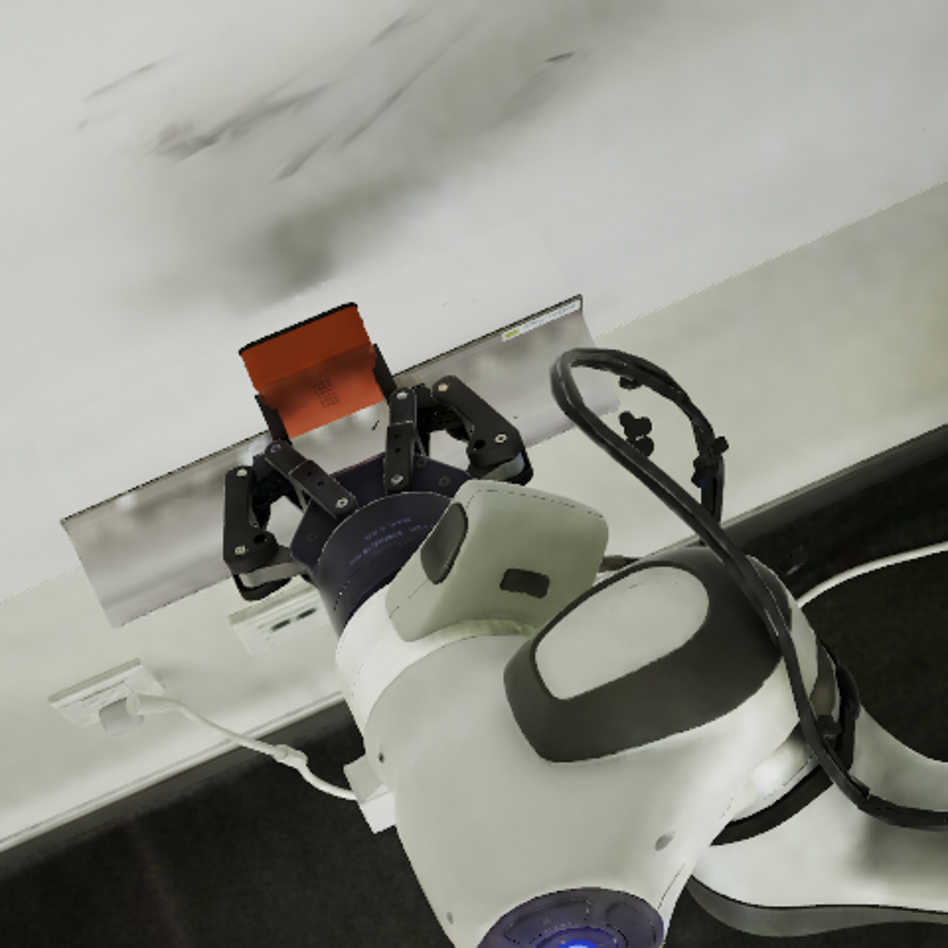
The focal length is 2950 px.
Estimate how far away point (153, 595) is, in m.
1.610
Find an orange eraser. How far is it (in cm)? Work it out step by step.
Position in the image: (287, 370)
Edge pixels: (258, 395), (373, 348)
Apparent size = √((373 - 258)² + (395 - 348)²) = 124 px
True size ≈ 5.5 cm
Depth = focal length · true size / apparent size = 2950 · 5.5 / 124 = 130.8 cm
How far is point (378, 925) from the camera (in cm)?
248.5
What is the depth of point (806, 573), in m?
2.528
